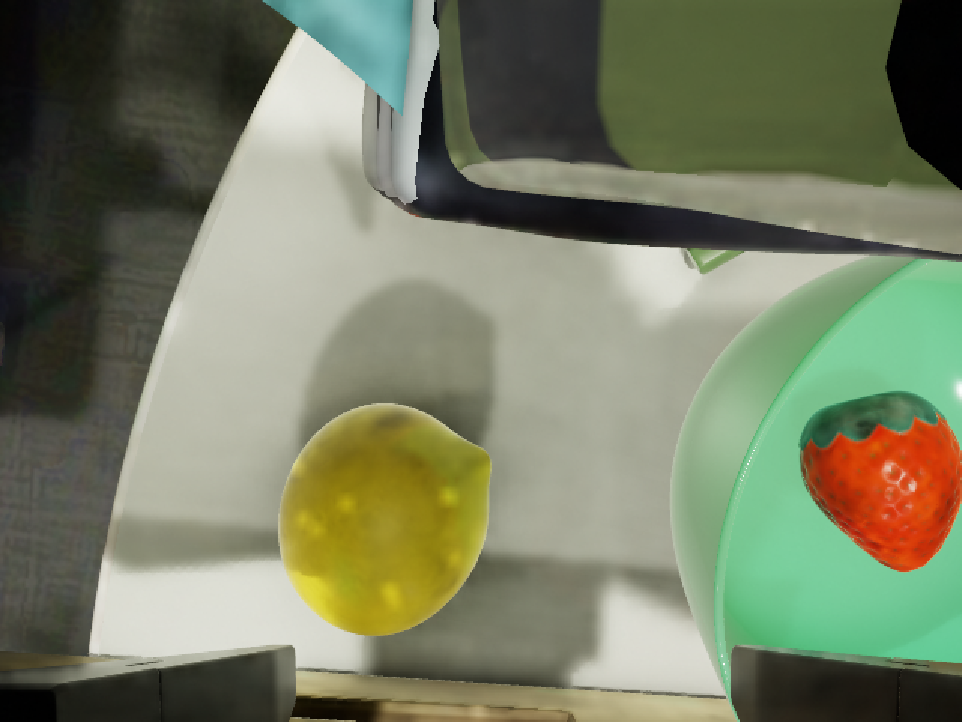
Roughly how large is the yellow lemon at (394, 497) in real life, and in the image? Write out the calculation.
Real size ≈ 5.7 cm
Edges: (321, 619), (440, 421)
Apparent size = √((440 − 321)² + (619 − 421)²) = 231 px
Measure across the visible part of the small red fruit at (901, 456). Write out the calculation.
Real size ≈ 4.3 cm
Edges: (834, 524), (943, 415)
Apparent size = √((943 − 834)² + (524 − 415)²) = 154 px
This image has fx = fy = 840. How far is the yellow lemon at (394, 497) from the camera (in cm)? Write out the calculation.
Depth = focal length × real size ÷ apparent size = 840 × 5.7 ÷ 231 = 20.7 cm
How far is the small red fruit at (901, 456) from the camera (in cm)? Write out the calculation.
Depth = focal length × real size ÷ apparent size = 840 × 4.3 ÷ 154 = 23.5 cm
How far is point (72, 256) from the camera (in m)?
0.91
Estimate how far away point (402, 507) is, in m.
0.19
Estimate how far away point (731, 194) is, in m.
0.02
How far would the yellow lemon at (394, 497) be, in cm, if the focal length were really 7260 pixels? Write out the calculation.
Depth = focal length × real size ÷ apparent size = 7260 × 5.7 ÷ 231 = 179.1 cm
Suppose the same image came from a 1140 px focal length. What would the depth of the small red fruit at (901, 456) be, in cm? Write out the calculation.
Depth = focal length × real size ÷ apparent size = 1140 × 4.3 ÷ 154 = 31.8 cm
